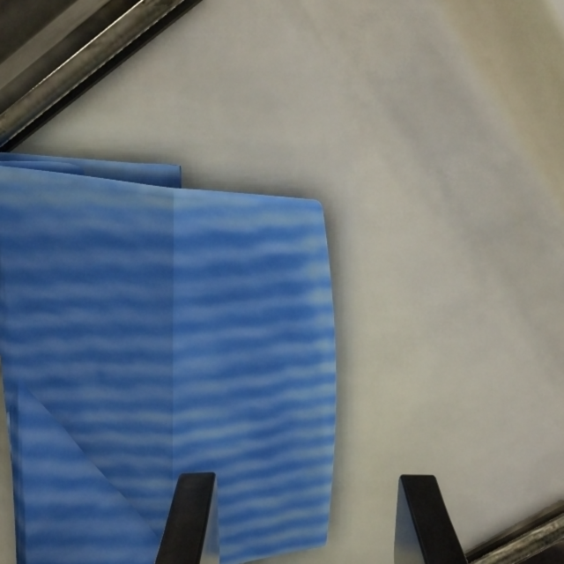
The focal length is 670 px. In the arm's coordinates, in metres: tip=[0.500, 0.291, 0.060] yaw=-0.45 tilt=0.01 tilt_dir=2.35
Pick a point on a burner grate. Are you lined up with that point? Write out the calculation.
Burner grate: pixel (142, 21)
Where the gripper would land: (301, 399)
Gap right in the image ≈ -0.036 m
Gap up in the image ≈ 0.096 m
Image right, in the arm's axes = (cos(yaw), sin(yaw)) = (cos(-0.45), sin(-0.45)) = (0.900, -0.435)
Image up, in the arm's axes = (-sin(yaw), cos(yaw)) = (0.435, 0.900)
Move = gap right * image right + gap up * image up = -0.036 * (0.900, -0.435) + 0.096 * (0.435, 0.900) = (0.009, 0.102) m
Target = tip + move = (0.500, 0.291) + (0.009, 0.102) = (0.509, 0.393) m
Distance to move = sqrt(0.009^2 + 0.102^2) = 0.102 m
Lined up (within 0.02 m)? 0.102 >= 0.02, so no
